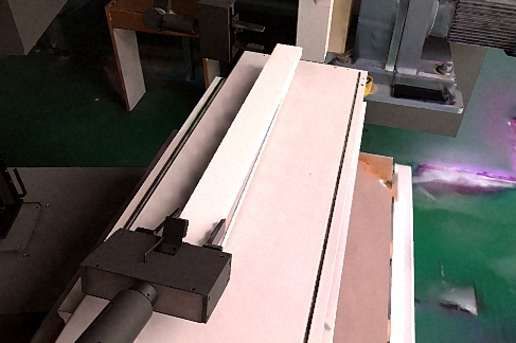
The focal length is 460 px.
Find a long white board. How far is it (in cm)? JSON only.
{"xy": [205, 200], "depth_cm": 70.8}
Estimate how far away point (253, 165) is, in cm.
83.9
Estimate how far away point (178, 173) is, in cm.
83.0
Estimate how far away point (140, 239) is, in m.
0.586
